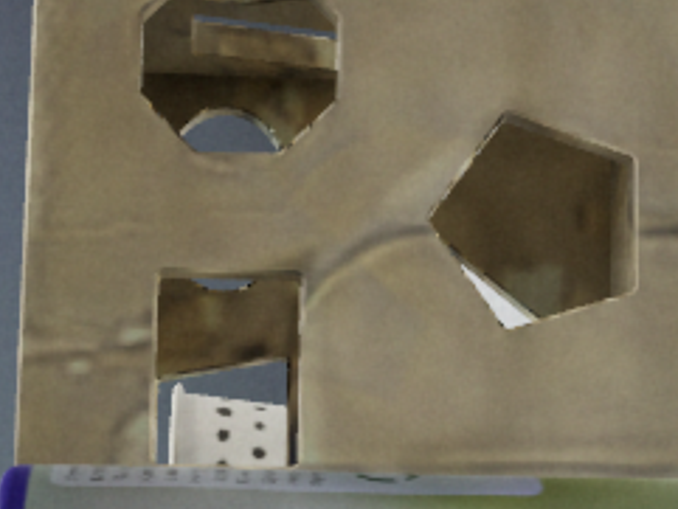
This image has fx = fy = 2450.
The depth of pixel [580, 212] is 0.619 m.
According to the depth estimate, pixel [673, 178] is 0.489 m from the camera.
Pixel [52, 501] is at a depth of 0.375 m.
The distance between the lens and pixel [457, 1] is 0.493 m.
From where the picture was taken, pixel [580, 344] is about 0.481 m away.
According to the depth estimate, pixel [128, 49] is 0.487 m from the camera.
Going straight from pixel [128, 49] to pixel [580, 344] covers 0.106 m.
